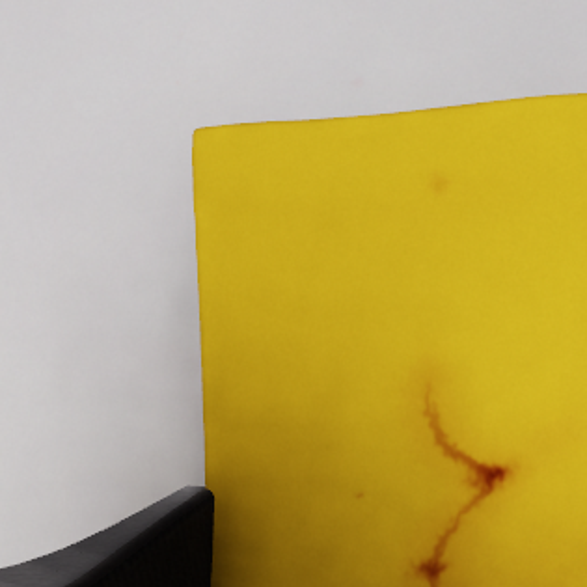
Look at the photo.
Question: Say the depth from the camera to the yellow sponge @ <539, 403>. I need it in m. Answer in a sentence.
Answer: I'd say 0.107 m.

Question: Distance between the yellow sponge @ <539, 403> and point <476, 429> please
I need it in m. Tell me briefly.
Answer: Just about 0.012 m.

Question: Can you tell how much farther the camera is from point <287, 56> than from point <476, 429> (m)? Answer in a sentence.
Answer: My estimate is 0.135 m.

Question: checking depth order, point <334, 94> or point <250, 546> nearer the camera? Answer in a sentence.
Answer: The nearer one is point <250, 546>.

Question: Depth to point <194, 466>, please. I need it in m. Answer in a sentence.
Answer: I'd say 0.216 m.

